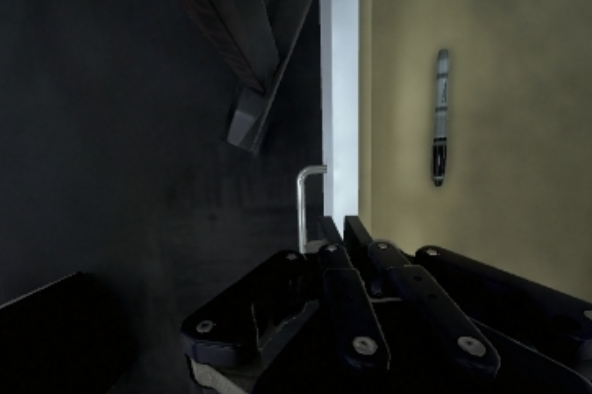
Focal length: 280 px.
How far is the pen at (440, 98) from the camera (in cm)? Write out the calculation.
Real span ≈ 8.4 cm
Endpoints: (439, 137), (443, 49)
Span in pixels = √((443 − 439)² + (137 − 49)²) = 88 px
Distance from the camera = focal length × real span ÷ span in pixels = 280 × 8.4 ÷ 88 = 26.7 cm
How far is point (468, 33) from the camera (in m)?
0.284
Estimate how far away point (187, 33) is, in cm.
84.6
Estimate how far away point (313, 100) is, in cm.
84.5
